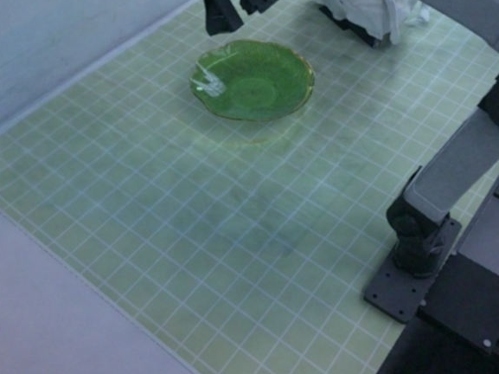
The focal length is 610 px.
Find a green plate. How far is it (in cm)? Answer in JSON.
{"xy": [250, 61], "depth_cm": 120.5}
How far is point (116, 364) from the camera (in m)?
0.770
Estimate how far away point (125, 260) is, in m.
0.881
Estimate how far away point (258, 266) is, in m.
0.880
